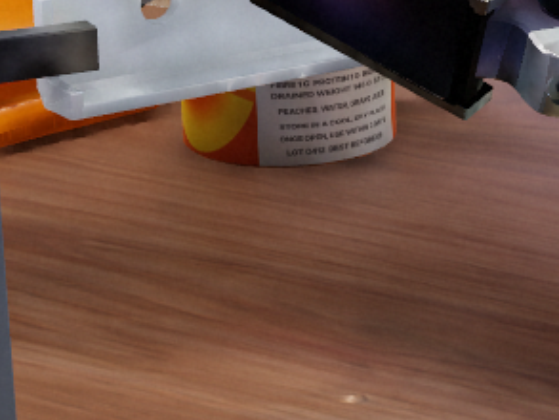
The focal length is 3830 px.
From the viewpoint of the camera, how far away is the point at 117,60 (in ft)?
3.111

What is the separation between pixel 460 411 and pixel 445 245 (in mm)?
127

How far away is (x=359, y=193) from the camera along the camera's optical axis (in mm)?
1090

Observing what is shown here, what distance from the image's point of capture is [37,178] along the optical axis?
3.659ft

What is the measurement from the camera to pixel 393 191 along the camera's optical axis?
1.091m

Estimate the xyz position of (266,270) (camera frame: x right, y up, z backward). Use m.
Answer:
(-0.004, -0.016, -1.029)

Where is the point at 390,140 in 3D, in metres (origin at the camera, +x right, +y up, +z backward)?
(0.033, 0.021, -1.134)

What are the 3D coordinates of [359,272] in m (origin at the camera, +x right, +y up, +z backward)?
(0.021, -0.017, -1.024)

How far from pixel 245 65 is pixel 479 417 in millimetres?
110

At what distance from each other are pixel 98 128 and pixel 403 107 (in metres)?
0.094

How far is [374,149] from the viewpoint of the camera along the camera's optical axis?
112.6 centimetres

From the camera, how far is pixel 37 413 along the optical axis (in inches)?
36.66

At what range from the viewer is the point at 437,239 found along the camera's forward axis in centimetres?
104.8

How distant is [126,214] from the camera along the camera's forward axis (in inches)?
42.49

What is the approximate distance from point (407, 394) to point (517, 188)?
0.168 metres

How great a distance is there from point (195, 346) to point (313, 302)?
4.3 cm

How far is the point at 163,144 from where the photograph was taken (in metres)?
1.144
